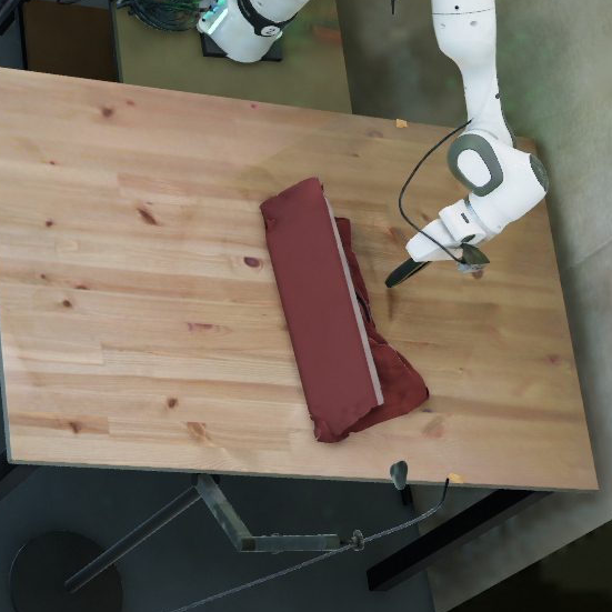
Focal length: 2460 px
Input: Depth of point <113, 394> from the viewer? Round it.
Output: ~4.2 meters
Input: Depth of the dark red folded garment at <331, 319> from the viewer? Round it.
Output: ~4.4 meters
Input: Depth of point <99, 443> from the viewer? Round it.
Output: ~4.1 meters
